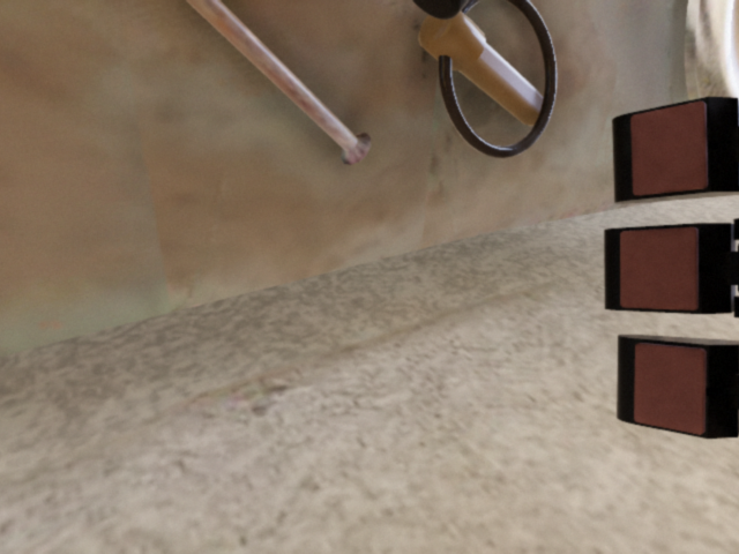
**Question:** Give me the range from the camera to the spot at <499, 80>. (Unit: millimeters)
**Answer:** Around 156 mm.

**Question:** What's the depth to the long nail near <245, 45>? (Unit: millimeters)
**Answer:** Around 113 mm.

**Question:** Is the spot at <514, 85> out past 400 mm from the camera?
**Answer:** No.

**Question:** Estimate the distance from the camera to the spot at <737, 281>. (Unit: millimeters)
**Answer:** Around 150 mm.

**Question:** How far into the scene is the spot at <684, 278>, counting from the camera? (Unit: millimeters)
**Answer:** Around 152 mm.

